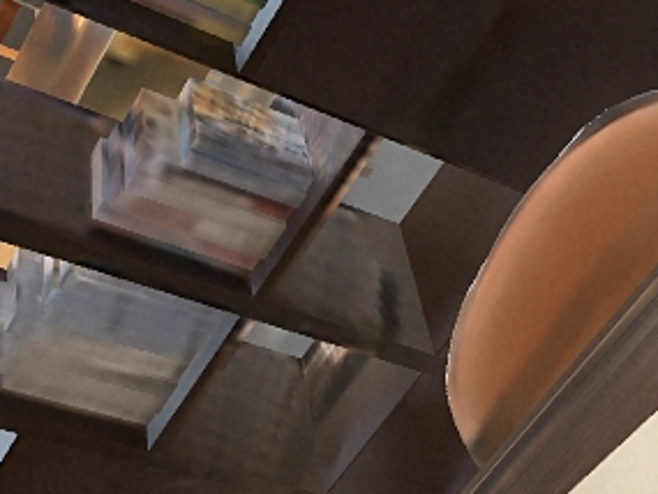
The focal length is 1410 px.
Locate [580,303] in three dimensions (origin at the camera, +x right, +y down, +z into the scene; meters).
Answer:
(0.241, 0.054, 1.336)

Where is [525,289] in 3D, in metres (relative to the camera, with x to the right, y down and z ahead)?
(0.187, 0.041, 1.334)

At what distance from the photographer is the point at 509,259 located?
1.327m

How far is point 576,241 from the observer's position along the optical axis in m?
1.311

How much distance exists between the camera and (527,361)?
4.432ft

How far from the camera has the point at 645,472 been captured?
3.172 ft

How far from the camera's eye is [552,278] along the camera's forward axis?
132.9 cm

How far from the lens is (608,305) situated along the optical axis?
4.384ft

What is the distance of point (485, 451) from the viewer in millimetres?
1355

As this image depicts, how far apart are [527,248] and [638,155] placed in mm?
143

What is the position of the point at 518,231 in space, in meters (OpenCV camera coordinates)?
(0.178, -0.014, 1.319)

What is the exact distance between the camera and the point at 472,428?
135.0cm

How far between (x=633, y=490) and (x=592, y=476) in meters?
0.050

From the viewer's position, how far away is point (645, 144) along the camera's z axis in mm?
1235

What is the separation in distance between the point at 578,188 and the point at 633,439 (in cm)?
35.2
